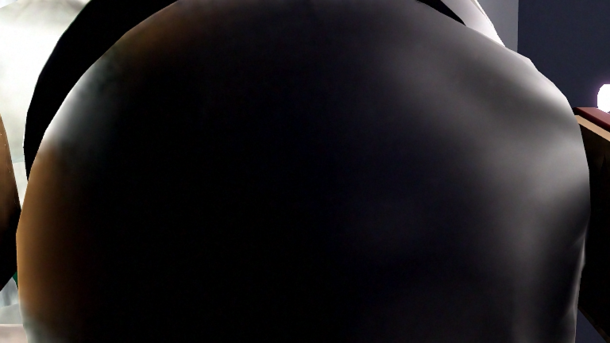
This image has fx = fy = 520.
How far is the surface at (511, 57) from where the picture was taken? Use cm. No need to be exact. 6 centimeters
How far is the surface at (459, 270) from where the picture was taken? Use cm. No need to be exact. 5 centimeters
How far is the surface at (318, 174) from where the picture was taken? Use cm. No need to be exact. 5 centimeters
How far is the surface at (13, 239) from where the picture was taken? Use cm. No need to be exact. 7 centimeters
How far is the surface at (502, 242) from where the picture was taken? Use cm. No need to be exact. 5 centimeters
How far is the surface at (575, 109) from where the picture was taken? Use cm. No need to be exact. 7 centimeters
